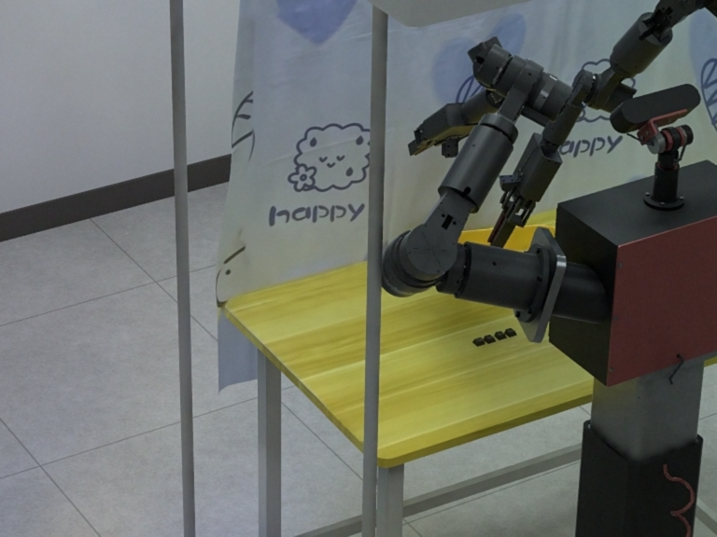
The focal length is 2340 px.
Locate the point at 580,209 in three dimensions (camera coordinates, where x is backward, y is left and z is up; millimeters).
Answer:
(-3797, -360, 96)

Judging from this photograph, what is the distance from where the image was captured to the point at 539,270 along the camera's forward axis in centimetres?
373.1

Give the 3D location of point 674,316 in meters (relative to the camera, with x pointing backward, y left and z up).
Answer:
(-3.833, -0.518, -0.079)

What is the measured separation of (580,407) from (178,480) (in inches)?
38.49

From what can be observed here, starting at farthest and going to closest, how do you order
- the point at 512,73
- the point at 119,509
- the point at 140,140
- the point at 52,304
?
the point at 140,140
the point at 52,304
the point at 119,509
the point at 512,73

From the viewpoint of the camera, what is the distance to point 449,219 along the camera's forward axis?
369.5cm

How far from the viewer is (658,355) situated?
151.77 inches

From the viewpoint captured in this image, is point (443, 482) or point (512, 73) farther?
point (443, 482)

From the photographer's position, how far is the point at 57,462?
5286mm

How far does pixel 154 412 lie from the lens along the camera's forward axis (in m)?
5.469

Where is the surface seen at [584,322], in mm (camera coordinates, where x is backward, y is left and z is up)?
(-3831, -371, -88)

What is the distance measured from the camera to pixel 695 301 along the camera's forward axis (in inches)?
151.38

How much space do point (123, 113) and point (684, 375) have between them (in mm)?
2613

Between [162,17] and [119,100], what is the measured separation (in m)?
0.248

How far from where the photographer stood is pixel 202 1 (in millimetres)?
6169

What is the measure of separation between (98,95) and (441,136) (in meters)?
2.054

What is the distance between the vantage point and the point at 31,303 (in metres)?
5.888

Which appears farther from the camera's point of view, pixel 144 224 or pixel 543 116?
pixel 144 224

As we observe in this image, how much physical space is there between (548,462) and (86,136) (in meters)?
1.773

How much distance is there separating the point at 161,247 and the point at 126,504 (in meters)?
1.149

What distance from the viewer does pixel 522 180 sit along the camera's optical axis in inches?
173.41

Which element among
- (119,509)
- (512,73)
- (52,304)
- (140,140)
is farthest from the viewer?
(140,140)

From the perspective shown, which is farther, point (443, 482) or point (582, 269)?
point (443, 482)
